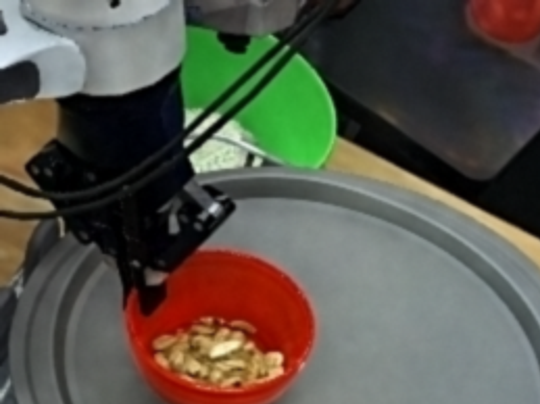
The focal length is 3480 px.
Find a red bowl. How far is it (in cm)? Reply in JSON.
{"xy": [272, 294], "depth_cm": 203.4}
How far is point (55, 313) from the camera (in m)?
2.058
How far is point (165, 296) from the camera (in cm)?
202.1
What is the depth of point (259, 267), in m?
2.030
